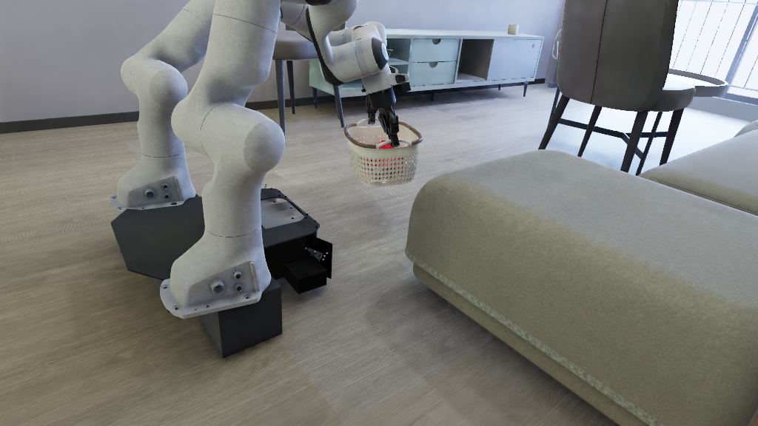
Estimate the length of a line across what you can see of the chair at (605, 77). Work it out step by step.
True size ≈ 52.6 cm
Edge pixels: (557, 68), (694, 94)
Apparent size = sqrt((694 - 557)^2 + (94 - 68)^2) = 139 px
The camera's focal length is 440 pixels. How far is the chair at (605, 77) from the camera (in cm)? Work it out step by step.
Distance from the camera = focal length * true size / apparent size = 440 * 52.6 / 139 = 166.5 cm
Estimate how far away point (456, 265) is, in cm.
103.3
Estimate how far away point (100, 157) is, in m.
1.894
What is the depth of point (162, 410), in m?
0.828
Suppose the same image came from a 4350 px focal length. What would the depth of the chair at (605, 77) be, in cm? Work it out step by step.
Distance from the camera = focal length * true size / apparent size = 4350 * 52.6 / 139 = 1646.1 cm
